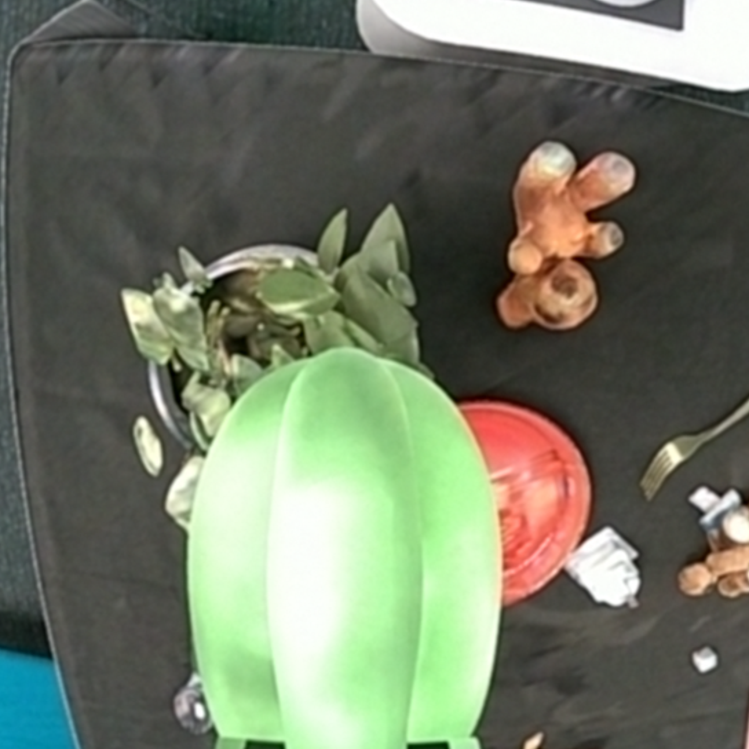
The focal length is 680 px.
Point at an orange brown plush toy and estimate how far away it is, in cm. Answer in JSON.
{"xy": [547, 298], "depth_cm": 44.9}
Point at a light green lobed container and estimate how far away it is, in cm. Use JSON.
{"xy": [360, 545], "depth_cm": 7.5}
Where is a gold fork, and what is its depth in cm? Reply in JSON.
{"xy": [689, 444], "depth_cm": 52.1}
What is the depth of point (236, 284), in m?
0.371
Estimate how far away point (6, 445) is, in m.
1.091
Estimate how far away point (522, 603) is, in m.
0.550
